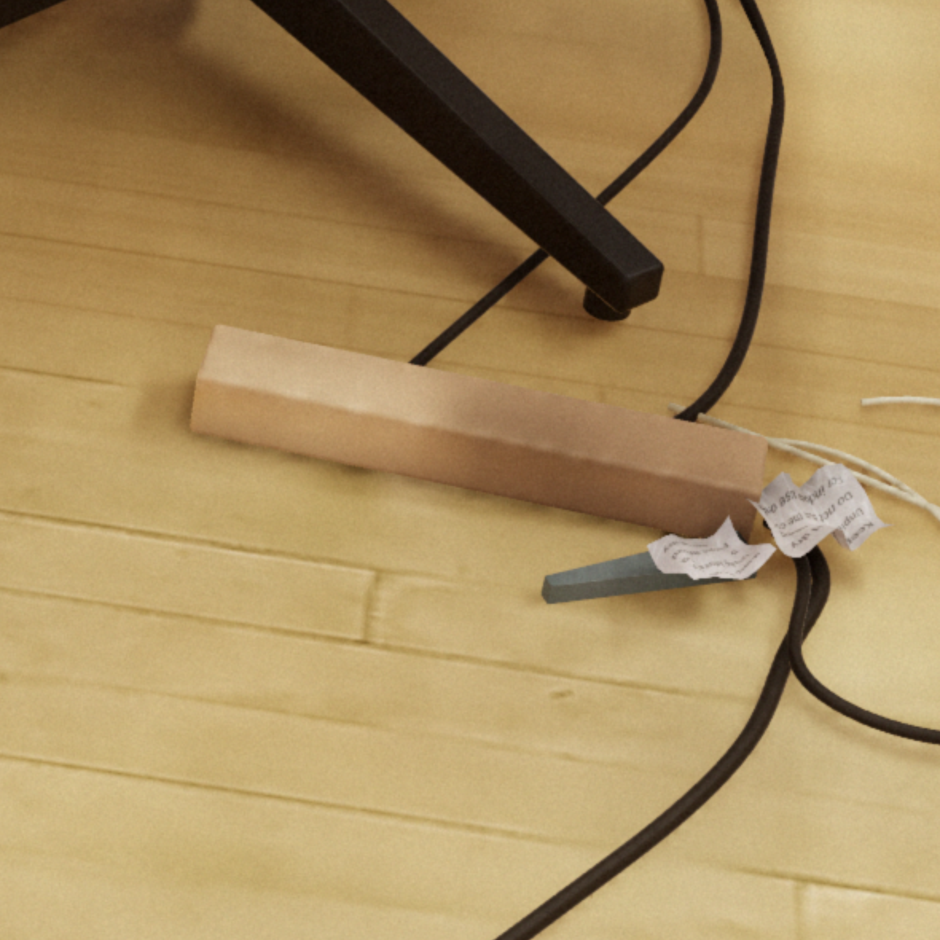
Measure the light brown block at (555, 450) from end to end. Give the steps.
True size ≈ 27.9 cm
Edge pixels: (197, 377), (761, 493)
Apparent size = √((761 − 197)² + (493 − 377)²) = 576 px
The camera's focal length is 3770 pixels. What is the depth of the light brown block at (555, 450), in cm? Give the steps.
Depth = focal length × true size / apparent size = 3770 × 27.9 / 576 = 182.6 cm
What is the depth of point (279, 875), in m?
1.629
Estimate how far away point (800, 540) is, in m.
1.804
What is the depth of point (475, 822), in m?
1.668
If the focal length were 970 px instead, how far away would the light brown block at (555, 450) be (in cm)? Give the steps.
Depth = focal length × true size / apparent size = 970 × 27.9 / 576 = 47.0 cm
